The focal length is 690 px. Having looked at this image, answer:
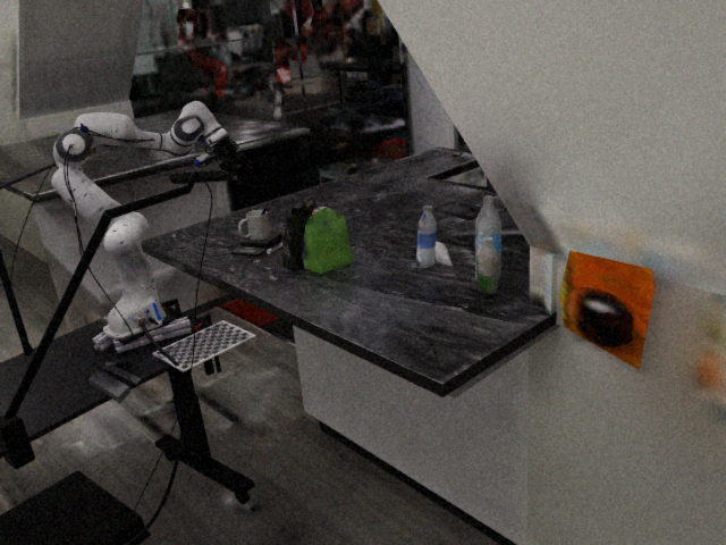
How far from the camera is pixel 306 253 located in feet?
7.747

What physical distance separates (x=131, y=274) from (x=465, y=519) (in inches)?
61.44

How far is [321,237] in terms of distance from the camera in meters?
2.350

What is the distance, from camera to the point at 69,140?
224.3 cm

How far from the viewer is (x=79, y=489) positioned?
260.3 centimetres

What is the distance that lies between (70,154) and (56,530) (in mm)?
1289

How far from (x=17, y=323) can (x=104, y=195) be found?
22.27 inches

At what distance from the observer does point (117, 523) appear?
240.6 centimetres

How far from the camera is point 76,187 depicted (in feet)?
7.531

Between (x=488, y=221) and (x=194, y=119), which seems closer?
(x=488, y=221)

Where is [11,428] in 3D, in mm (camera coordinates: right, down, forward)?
(-968, 430, 1916)

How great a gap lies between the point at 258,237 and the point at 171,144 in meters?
0.462

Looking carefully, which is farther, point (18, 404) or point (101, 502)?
point (101, 502)

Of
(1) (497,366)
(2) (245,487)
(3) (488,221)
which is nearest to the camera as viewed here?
(1) (497,366)

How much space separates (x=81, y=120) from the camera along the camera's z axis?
2.329m

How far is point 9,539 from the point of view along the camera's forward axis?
238.8 centimetres

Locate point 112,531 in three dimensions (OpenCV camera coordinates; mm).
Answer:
(-854, 885, 2371)
